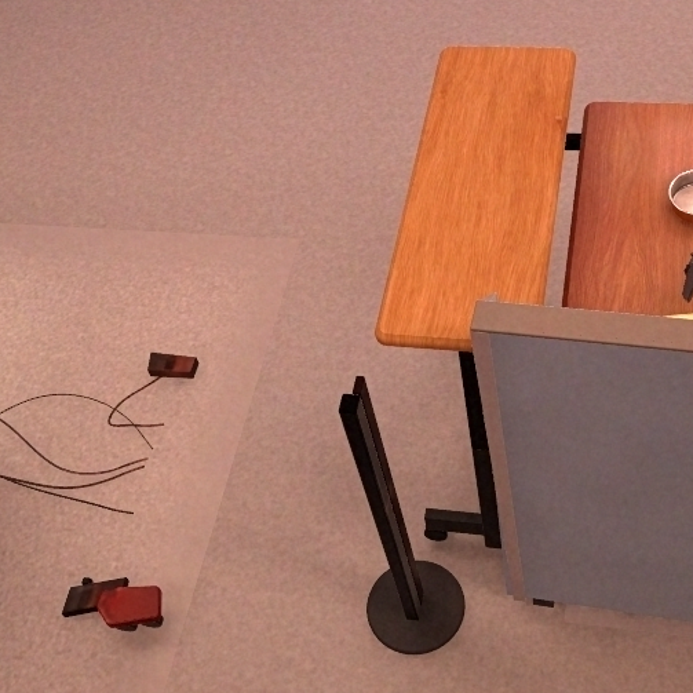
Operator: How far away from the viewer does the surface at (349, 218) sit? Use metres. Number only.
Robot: 2.62
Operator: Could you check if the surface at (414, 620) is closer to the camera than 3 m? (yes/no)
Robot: Yes.
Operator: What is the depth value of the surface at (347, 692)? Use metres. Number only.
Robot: 1.92
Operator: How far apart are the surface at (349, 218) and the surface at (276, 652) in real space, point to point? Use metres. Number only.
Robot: 1.11
